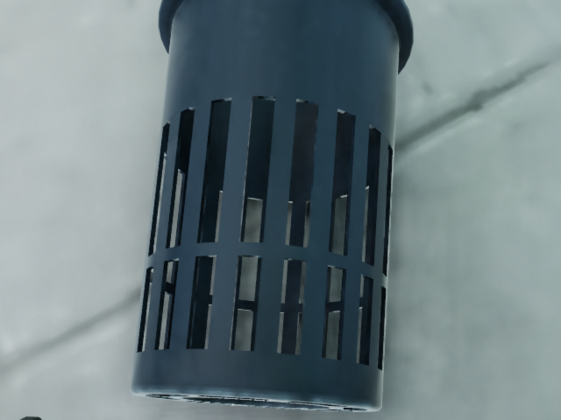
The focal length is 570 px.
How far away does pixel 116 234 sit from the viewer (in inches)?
7.63

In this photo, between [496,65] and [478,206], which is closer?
[478,206]

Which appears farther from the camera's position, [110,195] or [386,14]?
[110,195]

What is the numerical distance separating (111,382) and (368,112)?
4.38 inches

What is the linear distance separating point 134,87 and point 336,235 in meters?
0.096

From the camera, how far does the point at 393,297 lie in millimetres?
184

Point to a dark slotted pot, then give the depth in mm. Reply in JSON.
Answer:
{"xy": [294, 45], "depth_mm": 140}

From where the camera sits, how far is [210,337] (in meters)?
0.118

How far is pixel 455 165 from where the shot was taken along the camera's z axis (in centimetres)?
20.4

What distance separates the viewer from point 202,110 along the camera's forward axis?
0.457 ft

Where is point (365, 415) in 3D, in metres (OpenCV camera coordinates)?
(0.026, 0.062, 0.170)

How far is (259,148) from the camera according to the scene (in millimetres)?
204

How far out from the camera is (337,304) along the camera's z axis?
0.570 feet

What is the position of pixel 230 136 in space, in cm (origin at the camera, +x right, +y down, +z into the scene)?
(-1.2, -1.7, 13.3)

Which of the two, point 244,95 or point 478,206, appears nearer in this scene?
point 244,95

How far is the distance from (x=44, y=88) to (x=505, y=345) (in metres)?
0.188

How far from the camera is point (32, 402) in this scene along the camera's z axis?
0.564 ft

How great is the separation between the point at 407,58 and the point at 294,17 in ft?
0.173
